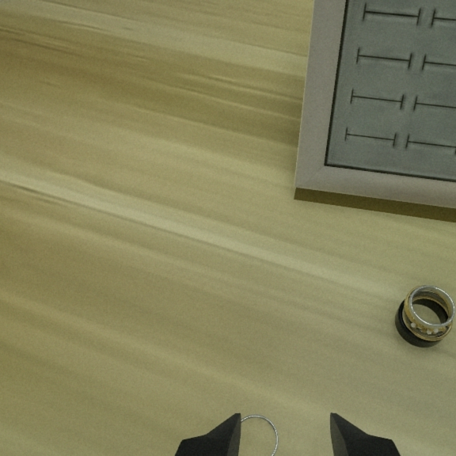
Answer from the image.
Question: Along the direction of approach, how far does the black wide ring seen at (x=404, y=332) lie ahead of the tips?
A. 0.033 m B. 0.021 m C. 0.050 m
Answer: C. 0.050 m

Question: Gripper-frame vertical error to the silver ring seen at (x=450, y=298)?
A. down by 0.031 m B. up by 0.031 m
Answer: B. up by 0.031 m

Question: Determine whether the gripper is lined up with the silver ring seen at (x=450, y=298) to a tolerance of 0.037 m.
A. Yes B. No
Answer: B. No

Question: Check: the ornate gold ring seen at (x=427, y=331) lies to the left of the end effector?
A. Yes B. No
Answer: B. No

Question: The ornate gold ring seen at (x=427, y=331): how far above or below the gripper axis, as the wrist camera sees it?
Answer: up by 0.018 m

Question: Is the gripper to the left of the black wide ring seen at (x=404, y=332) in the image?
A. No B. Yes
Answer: B. Yes

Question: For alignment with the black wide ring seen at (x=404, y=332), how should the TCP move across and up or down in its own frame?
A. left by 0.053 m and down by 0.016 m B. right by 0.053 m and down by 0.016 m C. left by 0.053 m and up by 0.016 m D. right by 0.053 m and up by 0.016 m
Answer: D. right by 0.053 m and up by 0.016 m

